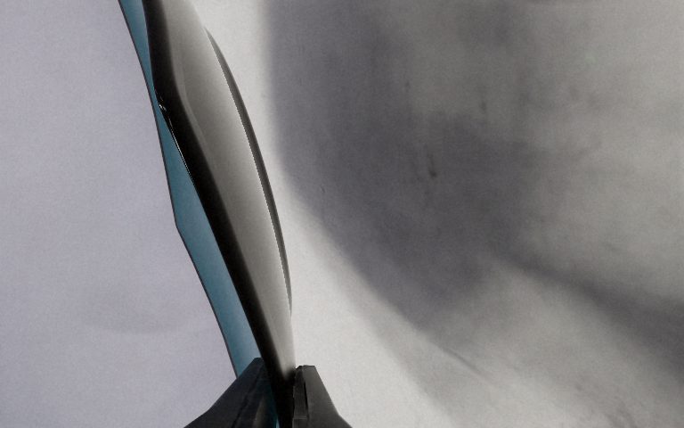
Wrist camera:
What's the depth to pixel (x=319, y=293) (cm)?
31.7 centimetres
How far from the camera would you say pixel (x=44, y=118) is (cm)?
40.7 centimetres
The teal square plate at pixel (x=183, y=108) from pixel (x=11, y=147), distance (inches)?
15.8 inches
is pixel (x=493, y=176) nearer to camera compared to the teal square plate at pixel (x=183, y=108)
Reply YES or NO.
NO
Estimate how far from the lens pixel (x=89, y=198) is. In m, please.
0.432 metres
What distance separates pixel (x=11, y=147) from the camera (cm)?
40.0 centimetres
